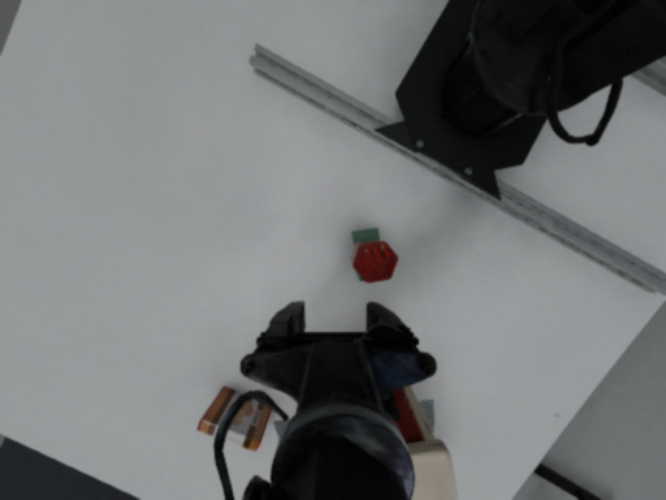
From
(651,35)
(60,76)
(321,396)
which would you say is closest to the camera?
(321,396)

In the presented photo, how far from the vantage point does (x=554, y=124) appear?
13.2 cm

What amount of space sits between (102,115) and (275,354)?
369 mm

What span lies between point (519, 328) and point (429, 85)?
0.328m

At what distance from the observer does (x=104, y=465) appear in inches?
11.37

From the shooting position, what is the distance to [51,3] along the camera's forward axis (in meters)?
0.231

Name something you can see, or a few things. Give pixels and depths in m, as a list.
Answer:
- red hexagonal block (364, 255): 0.185 m

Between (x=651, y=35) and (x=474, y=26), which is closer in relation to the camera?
(x=651, y=35)

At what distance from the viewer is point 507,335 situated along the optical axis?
26.6cm

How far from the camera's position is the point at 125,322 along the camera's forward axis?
26.8 cm

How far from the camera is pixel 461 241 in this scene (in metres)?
0.254

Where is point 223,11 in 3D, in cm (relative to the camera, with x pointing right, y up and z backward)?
(-13.0, 28.3, -23.0)

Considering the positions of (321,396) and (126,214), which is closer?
(321,396)

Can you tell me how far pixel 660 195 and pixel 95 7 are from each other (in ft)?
2.404

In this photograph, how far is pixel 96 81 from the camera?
238 millimetres

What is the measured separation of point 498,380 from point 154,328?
0.486 m

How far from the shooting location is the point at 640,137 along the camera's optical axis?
240 millimetres

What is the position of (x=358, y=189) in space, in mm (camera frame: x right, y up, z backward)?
(33, 78, -249)
